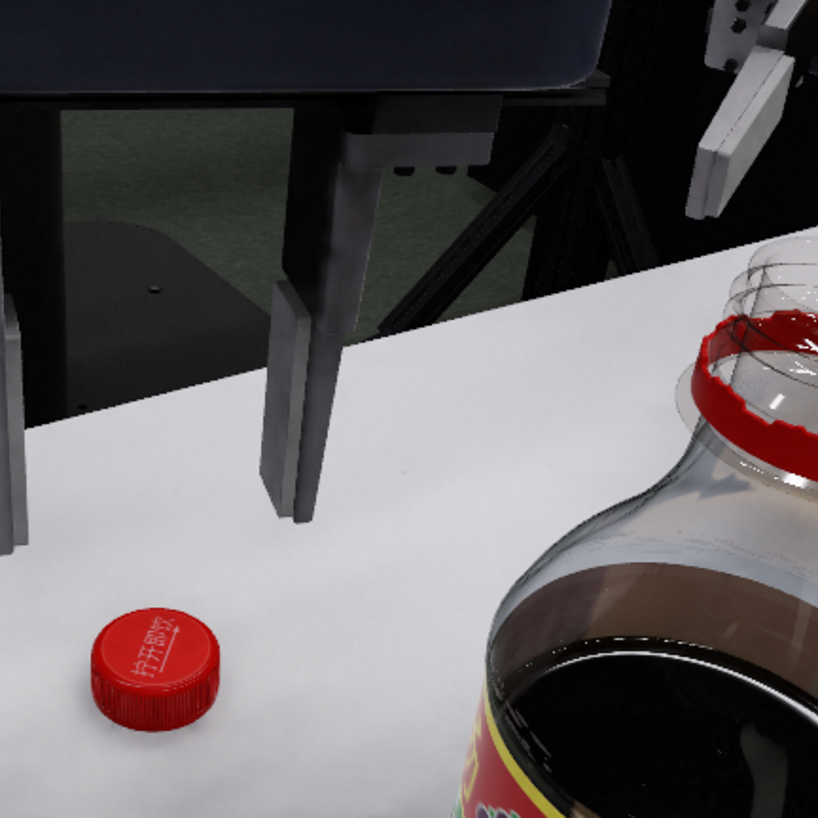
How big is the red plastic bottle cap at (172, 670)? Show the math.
Physical size ≈ 2.9 cm
Edge pixels: (91, 670), (219, 670)
Size in pixels = 219 − 91 = 128 px
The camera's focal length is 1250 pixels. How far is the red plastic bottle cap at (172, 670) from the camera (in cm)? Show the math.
Distance from the camera = focal length × physical size / size in pixels = 1250 × 2.9 / 128 = 28.3 cm
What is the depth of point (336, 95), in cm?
21.2
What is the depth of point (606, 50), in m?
1.621
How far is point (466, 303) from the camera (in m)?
1.977
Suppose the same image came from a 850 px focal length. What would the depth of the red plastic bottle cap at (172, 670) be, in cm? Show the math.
Distance from the camera = focal length × physical size / size in pixels = 850 × 2.9 / 128 = 19.3 cm
